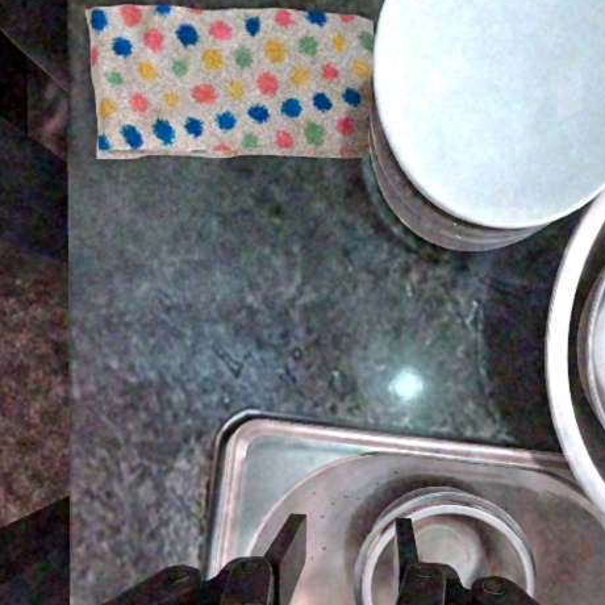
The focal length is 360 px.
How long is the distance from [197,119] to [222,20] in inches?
2.78

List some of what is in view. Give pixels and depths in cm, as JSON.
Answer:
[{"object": "polka dot cloth", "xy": [311, 104], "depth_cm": 29.9}]

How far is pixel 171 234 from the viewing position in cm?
30.7

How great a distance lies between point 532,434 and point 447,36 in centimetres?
26.7

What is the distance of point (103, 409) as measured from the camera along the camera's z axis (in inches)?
11.46

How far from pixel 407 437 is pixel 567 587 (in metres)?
0.26

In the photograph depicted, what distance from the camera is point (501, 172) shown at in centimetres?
23.1

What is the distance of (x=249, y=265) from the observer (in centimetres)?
29.5

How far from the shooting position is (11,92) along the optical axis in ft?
4.07

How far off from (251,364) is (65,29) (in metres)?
0.74

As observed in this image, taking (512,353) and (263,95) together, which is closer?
(512,353)

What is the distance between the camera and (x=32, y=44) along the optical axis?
0.81 metres

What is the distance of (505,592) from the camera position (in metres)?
0.07

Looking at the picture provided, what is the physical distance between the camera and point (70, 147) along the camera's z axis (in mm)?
328

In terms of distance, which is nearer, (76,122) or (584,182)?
(584,182)

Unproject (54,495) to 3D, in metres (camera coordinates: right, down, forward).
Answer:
(-0.660, 0.562, 1.086)

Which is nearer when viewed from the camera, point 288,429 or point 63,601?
point 288,429

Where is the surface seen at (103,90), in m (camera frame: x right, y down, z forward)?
(-0.126, -0.135, 0.323)
